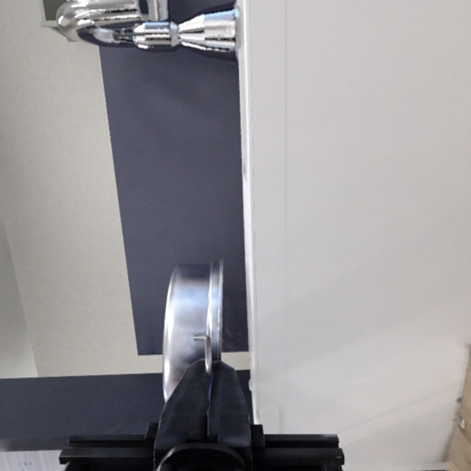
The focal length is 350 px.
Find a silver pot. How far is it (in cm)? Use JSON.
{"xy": [185, 298], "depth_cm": 19.2}
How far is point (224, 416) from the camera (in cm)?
13.1
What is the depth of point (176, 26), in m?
0.228
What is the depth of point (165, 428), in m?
0.126
